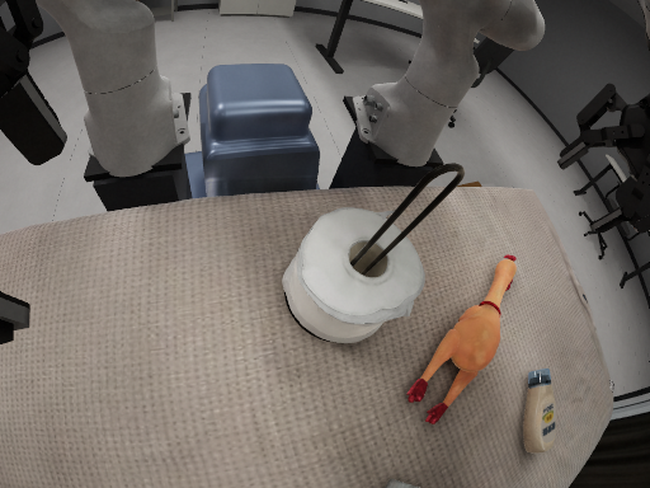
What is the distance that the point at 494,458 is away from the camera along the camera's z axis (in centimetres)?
28.0

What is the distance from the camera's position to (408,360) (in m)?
0.330

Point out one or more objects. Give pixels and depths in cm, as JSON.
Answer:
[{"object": "black paper towel holder", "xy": [425, 212], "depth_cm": 20.2}, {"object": "cream mayonnaise bottle", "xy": [546, 408], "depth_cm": 29.4}, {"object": "orange rubber chicken", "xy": [466, 355], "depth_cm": 31.1}]

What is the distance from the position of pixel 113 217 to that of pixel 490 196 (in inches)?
28.46

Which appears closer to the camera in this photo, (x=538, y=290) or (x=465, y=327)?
(x=465, y=327)

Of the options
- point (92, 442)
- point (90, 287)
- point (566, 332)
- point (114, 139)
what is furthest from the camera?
point (566, 332)

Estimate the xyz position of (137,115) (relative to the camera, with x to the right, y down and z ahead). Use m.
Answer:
(-0.245, -0.169, 0.282)

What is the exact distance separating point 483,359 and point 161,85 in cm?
58.1

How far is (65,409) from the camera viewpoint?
7.14 inches

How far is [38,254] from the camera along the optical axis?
24.8 centimetres

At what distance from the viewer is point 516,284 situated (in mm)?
452

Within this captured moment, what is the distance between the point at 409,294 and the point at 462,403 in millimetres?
217

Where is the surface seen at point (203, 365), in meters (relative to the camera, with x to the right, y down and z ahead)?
(-0.133, 0.133, 0.267)

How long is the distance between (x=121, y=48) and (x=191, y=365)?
36.2 centimetres

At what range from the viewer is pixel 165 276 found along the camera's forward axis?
30.0 cm

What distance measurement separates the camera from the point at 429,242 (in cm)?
43.6

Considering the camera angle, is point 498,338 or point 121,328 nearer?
point 121,328

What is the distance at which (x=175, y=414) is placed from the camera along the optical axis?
0.230m
